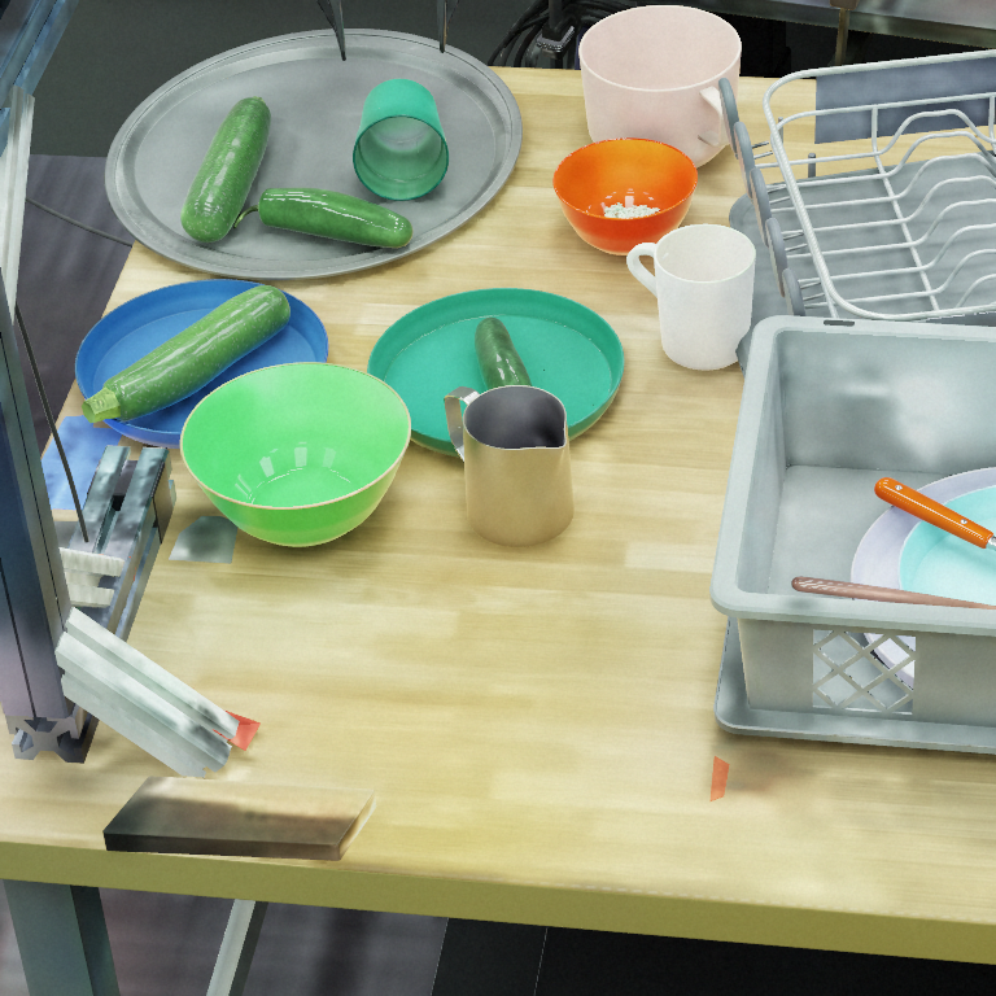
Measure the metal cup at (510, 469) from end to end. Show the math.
Actual size ≈ 10.9 cm
Edge pixels: (503, 386), (517, 547)
Size in pixels = √((517 - 503)² + (547 - 386)²) = 162 px
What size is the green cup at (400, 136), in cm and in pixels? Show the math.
Actual size ≈ 10.0 cm
Edge pixels: (400, 79), (400, 201)
Size in pixels = 201 - 79 = 122 px
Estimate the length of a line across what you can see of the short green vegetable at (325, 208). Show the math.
Actual size ≈ 3.6 cm
Edge pixels: (322, 237), (328, 190)
Size in pixels = √((328 - 322)² + (237 - 190)²) = 47 px
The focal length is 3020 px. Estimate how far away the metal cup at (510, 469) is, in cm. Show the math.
Depth = focal length · actual size / size in pixels = 3020 · 10.9 / 162 = 203.2 cm
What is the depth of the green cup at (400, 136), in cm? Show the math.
Depth = focal length · actual size / size in pixels = 3020 · 10.0 / 122 = 247.5 cm
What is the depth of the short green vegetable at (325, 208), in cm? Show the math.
Depth = focal length · actual size / size in pixels = 3020 · 3.6 / 47 = 231.3 cm
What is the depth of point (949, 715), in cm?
186.7
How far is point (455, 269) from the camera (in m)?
2.300
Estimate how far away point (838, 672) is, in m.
1.856
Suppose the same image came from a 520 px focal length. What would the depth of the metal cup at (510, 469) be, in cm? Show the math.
Depth = focal length · actual size / size in pixels = 520 · 10.9 / 162 = 35.0 cm
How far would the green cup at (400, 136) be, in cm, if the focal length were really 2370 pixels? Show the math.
Depth = focal length · actual size / size in pixels = 2370 · 10.0 / 122 = 194.3 cm
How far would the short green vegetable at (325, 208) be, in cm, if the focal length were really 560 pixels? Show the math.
Depth = focal length · actual size / size in pixels = 560 · 3.6 / 47 = 42.9 cm
